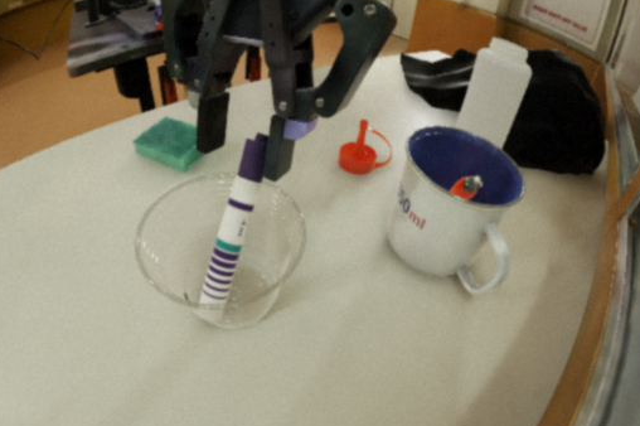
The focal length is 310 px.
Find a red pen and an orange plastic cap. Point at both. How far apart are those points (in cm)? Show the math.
Red pen: pixel (466, 188), depth ≈ 16.6 cm
Orange plastic cap: pixel (360, 155), depth ≈ 32.8 cm
Difference across the image ≈ 4.8 cm
Depth difference = 32.8 − 16.6 = 16.2 cm
Total distance = √(difference across the image² + depth difference²) = √(4.8² + 16.2²) = 16.9 cm
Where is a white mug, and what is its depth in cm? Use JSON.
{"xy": [435, 163], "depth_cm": 26.2}
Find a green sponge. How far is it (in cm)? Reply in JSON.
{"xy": [171, 144], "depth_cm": 30.9}
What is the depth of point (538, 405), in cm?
13.5
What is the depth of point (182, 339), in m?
0.173
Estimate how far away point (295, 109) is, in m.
0.149
